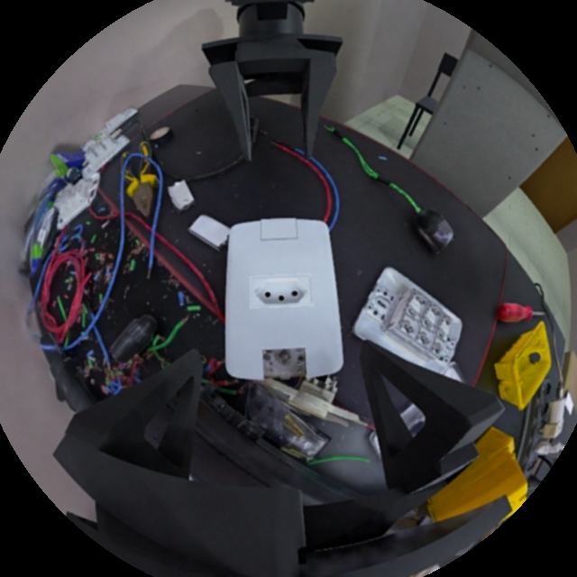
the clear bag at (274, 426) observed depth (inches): 6
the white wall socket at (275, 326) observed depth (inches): 5
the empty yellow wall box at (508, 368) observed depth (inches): 6
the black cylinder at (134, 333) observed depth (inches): 6
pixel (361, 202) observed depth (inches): 9
